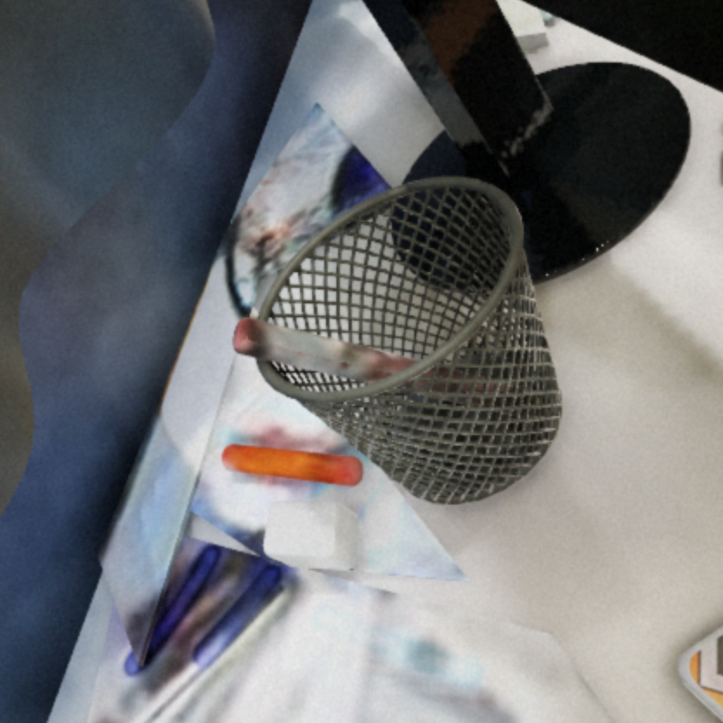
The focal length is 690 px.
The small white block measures 1.5 inches across.
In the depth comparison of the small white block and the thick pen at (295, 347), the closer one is the thick pen.
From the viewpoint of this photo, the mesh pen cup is 10.2 inches away.
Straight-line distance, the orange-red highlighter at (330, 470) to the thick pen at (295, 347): 3.5 inches.
